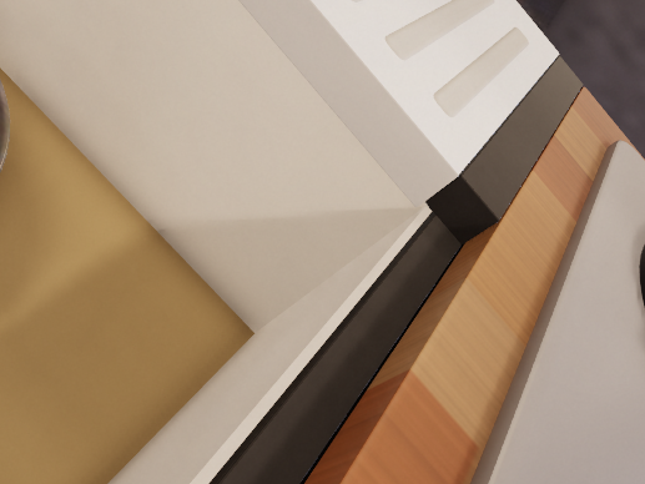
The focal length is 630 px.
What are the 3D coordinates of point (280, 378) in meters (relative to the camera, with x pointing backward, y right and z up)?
(-0.099, -0.007, -0.022)

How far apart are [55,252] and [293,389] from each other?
10.6cm

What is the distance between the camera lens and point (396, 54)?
0.155 meters

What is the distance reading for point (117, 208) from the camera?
197 mm

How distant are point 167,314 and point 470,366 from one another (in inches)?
4.08

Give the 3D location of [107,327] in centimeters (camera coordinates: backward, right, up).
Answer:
(-17.2, -6.1, -2.4)

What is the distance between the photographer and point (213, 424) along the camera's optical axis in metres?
0.107

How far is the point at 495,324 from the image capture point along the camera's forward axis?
0.124 metres

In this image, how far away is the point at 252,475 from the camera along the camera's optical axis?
0.285ft

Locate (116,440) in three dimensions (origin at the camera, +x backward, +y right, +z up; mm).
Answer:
(-155, -53, -51)

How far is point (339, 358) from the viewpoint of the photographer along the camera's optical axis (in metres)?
0.109

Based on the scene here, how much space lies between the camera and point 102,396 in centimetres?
16.0

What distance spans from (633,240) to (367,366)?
0.102 meters

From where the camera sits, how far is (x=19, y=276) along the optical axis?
16.5 cm

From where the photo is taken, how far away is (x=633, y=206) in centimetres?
19.0

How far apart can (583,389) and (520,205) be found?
0.051 m
